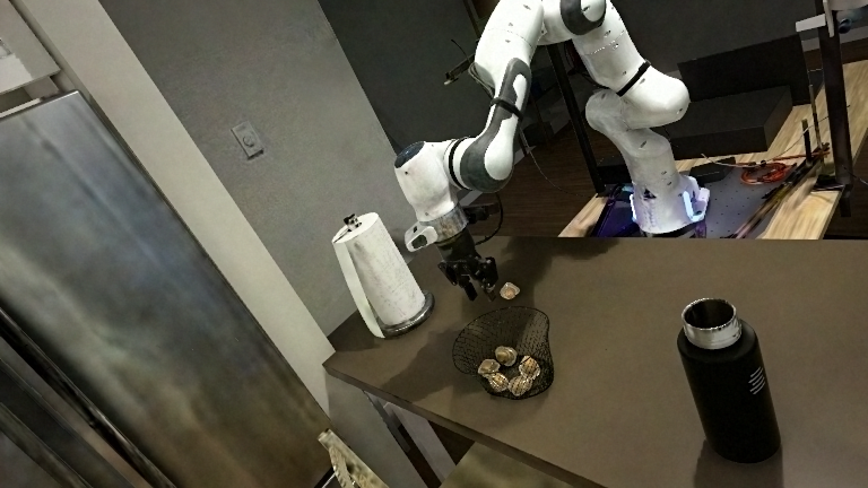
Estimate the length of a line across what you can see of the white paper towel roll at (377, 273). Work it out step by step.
True size ≈ 16.3 cm
Edges: (349, 289), (403, 259)
Size in the image = √((403 − 349)² + (289 − 259)²) = 62 px
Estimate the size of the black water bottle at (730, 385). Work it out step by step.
True size ≈ 23.3 cm
Edges: (703, 298), (755, 462)
Size in the image = √((755 − 703)² + (462 − 298)²) = 172 px
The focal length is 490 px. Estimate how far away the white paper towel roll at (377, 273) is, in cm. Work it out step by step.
Distance = focal length × true size ÷ size in the image = 490 × 16.3 ÷ 62 = 128.8 cm
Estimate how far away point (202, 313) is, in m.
1.123
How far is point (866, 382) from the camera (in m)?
0.681
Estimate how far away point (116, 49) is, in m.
1.053
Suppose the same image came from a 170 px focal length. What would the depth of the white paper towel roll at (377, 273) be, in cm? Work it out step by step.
Distance = focal length × true size ÷ size in the image = 170 × 16.3 ÷ 62 = 44.7 cm
